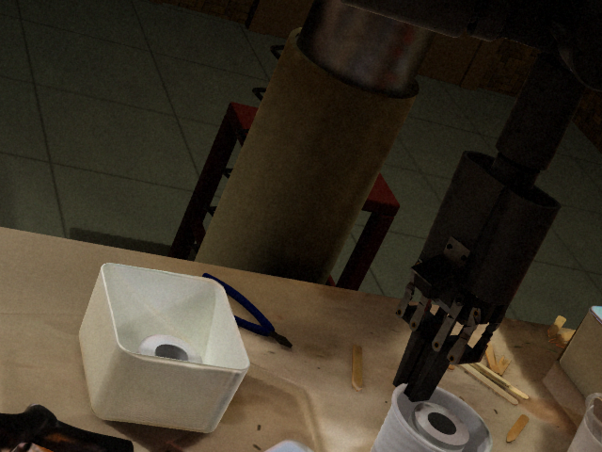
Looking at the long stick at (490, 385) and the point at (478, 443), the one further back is the long stick at (490, 385).
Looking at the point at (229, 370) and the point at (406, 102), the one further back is the point at (406, 102).
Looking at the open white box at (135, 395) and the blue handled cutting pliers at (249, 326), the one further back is the blue handled cutting pliers.
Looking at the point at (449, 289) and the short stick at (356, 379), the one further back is the short stick at (356, 379).
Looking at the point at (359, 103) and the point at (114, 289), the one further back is the point at (359, 103).
